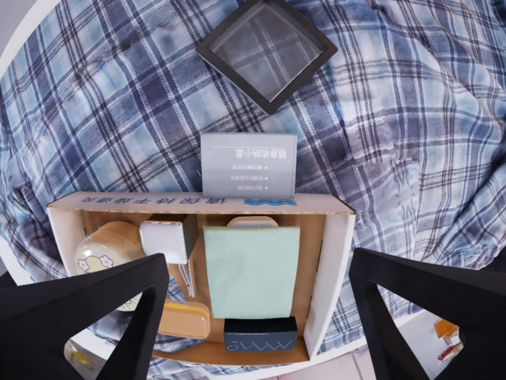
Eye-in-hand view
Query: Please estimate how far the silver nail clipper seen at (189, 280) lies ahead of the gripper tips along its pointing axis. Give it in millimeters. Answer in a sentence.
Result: Ignoring sideways offset, the silver nail clipper seen at (189, 280) is ahead of the fingertips along the tool axis by 83 mm.
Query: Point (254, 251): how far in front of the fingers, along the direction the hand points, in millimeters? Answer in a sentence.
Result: The approach-axis offset between the TCP and point (254, 251) is 72 mm.
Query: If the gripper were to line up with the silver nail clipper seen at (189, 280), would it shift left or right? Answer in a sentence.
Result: The lateral correction needed for the silver nail clipper seen at (189, 280) is to the left.
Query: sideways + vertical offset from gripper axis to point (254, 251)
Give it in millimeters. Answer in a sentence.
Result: The alignment correction needed for point (254, 251) in the gripper frame is 1 mm left and 38 mm down.
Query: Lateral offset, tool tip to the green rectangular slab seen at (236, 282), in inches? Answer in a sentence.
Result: The lateral offset of the green rectangular slab seen at (236, 282) from the gripper fingertips is 0.6 in left.
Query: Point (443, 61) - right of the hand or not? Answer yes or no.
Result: Yes.
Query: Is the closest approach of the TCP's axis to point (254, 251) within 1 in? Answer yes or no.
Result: No.
